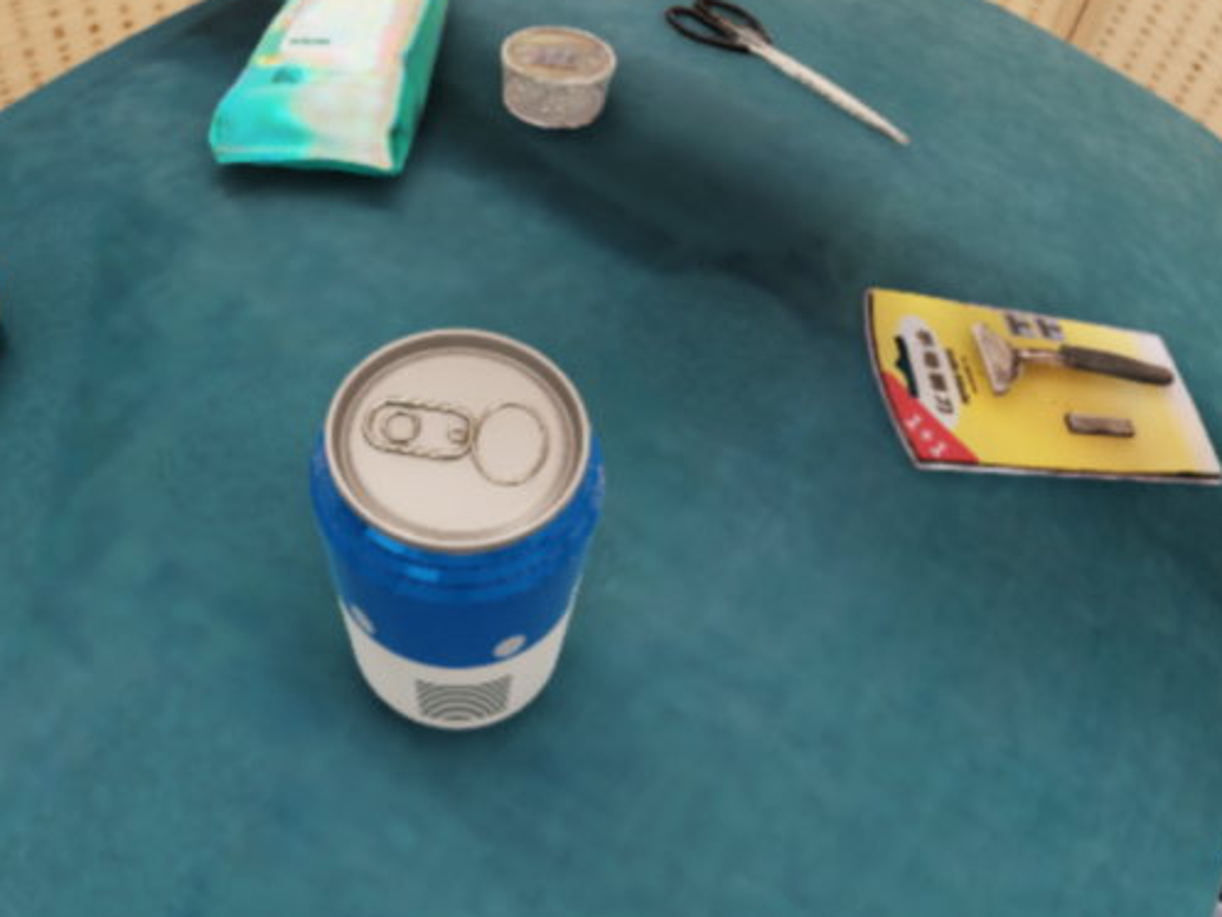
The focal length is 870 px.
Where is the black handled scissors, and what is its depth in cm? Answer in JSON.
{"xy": [736, 40], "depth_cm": 51.7}
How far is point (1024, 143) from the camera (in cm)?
50.4
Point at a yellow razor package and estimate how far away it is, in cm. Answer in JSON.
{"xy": [999, 421], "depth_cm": 34.9}
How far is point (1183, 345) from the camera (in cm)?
40.5
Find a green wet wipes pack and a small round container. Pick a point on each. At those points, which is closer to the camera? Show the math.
Green wet wipes pack: pixel (301, 79), depth ≈ 38.3 cm
Small round container: pixel (559, 116), depth ≈ 43.5 cm
Comparison: 38.3 < 43.5
Closer to the camera: green wet wipes pack
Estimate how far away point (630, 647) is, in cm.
27.6
